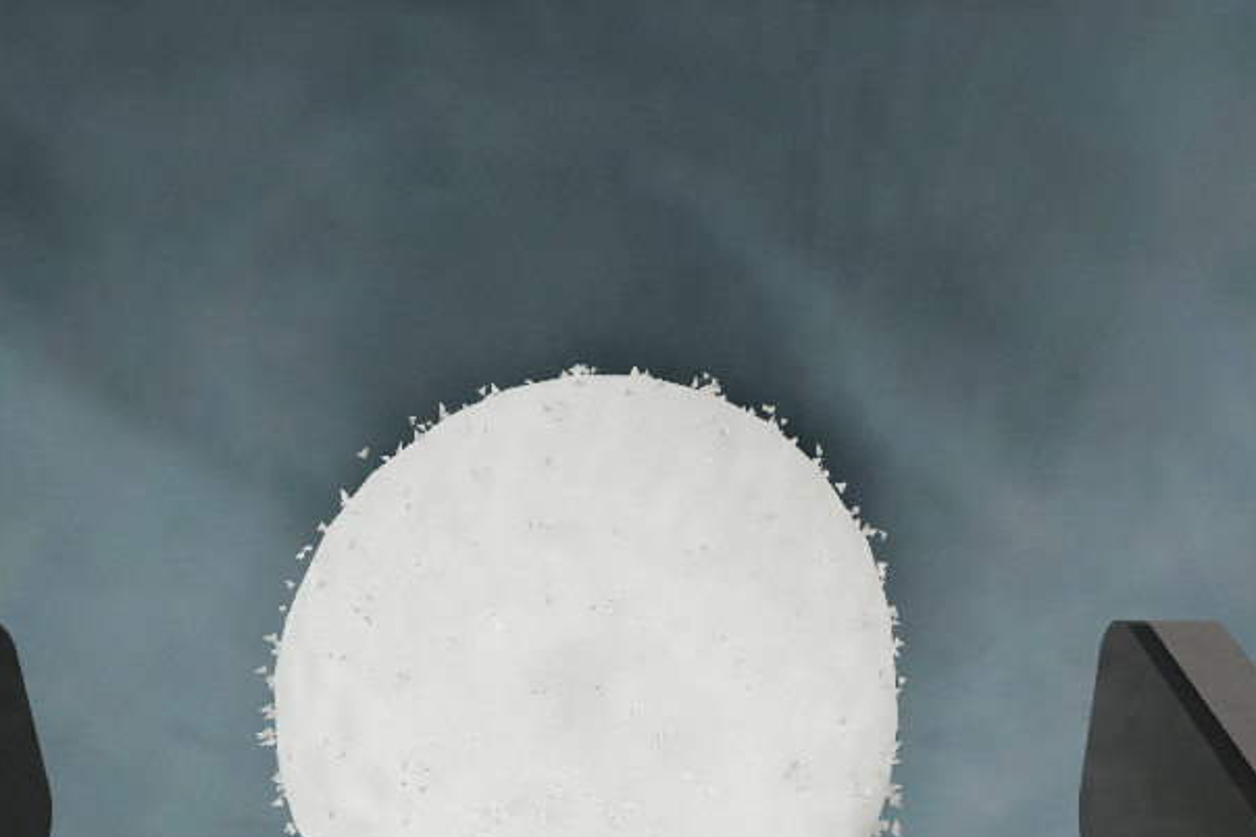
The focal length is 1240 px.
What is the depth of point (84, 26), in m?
0.12
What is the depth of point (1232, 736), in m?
0.07
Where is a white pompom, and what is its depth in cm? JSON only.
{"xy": [686, 602], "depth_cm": 9.1}
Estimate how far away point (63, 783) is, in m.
0.15
